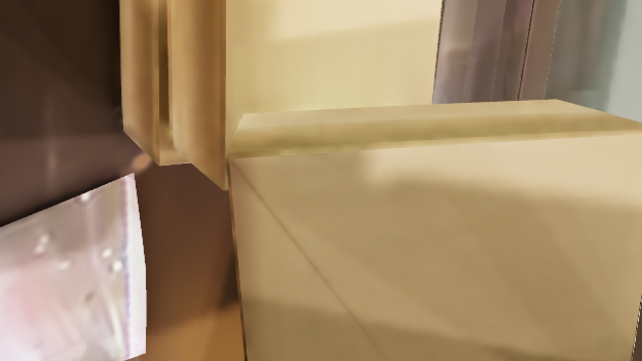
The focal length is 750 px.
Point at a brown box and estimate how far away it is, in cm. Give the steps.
Location: (486, 337)
Endpoints: (238, 297), (641, 297)
Apparent size = 641 − 238 = 403 px
True size ≈ 8.2 cm
Distance = focal length × true size ÷ apparent size = 750 × 8.2 ÷ 403 = 15.3 cm
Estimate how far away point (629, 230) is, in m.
0.148
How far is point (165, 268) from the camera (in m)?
0.320
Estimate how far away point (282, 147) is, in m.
0.128
